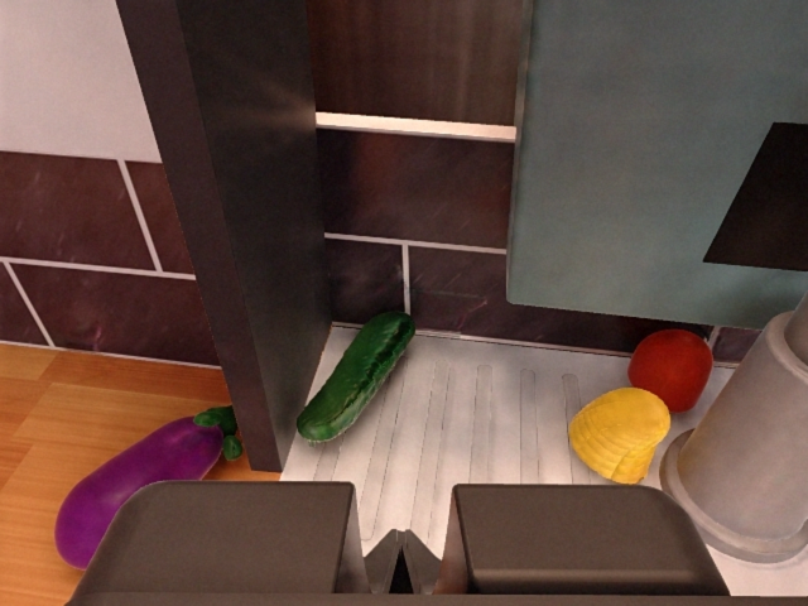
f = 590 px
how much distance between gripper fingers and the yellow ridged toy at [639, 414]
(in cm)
about 9.4 centimeters
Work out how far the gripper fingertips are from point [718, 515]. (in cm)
about 11.0 centimeters
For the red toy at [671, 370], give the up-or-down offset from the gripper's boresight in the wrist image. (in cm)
0.3 centimeters up
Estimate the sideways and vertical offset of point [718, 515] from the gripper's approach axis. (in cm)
10.4 centimeters right, then 2.2 centimeters down
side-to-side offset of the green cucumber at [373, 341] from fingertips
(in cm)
1.1 centimeters left
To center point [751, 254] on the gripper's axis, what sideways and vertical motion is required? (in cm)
10.4 centimeters right, then 6.0 centimeters up
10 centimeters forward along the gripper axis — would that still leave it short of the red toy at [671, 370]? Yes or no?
no
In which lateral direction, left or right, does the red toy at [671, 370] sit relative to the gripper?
right
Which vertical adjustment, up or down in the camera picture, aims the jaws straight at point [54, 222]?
up
